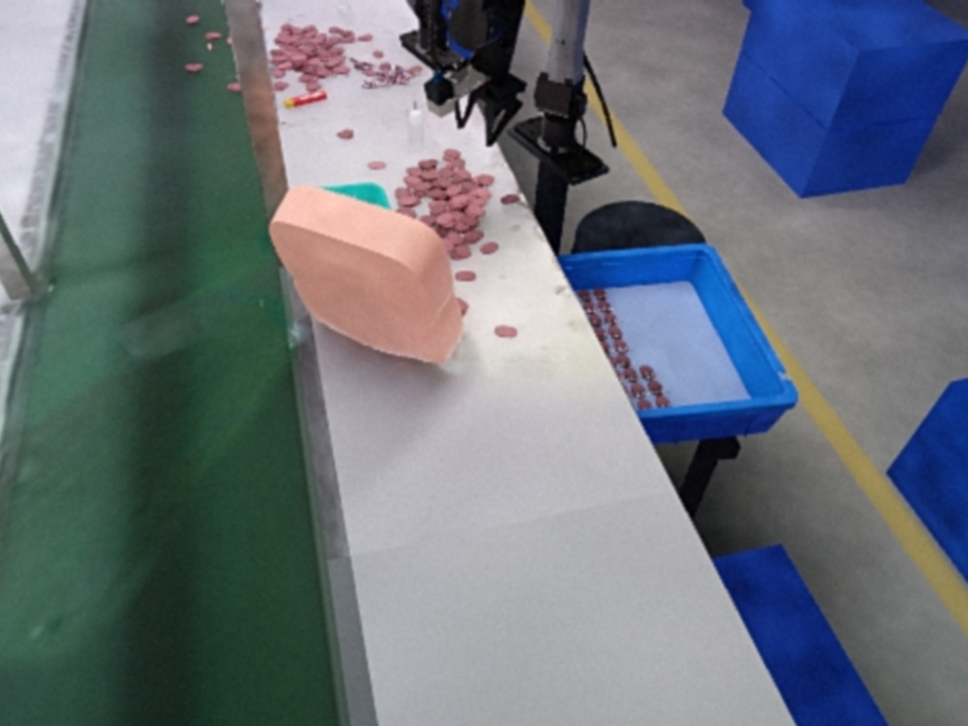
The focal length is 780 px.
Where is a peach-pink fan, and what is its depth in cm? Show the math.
Position in the image: (377, 263)
Edge pixels: (273, 243), (459, 305)
Span in pixels = sqrt((459 - 273)**2 + (305 - 243)**2) = 196 px
Actual span ~ 25.6 cm
Depth = focal length * actual span / span in pixels = 780 * 25.6 / 196 = 101.9 cm
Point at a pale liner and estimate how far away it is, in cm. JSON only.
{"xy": [702, 358], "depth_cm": 141.6}
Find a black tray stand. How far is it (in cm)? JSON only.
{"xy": [698, 468], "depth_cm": 140.2}
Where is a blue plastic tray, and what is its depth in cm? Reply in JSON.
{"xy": [617, 267], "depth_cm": 150.9}
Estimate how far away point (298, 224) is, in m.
0.952
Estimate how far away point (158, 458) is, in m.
0.997
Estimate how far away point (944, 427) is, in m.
1.665
